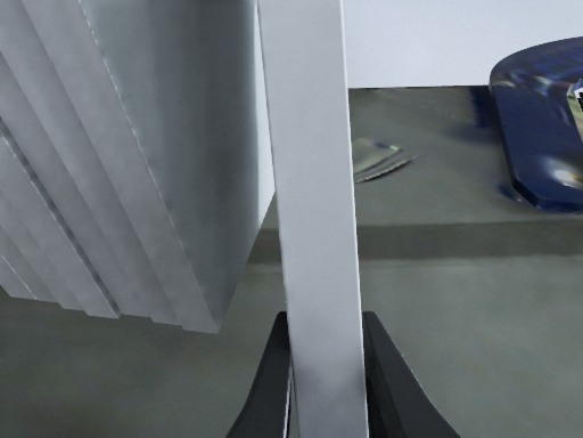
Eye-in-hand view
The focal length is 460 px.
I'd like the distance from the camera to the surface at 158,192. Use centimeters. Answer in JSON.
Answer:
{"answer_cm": 14.0}
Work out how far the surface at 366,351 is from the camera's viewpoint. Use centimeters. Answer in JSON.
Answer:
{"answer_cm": 11.1}
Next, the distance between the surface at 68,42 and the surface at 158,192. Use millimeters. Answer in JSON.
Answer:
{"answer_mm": 47}
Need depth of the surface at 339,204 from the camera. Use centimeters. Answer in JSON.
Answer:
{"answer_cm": 9.4}
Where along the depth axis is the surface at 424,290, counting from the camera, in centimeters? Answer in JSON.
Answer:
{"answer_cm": 41.6}
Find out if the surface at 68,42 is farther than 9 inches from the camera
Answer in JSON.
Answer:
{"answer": false}
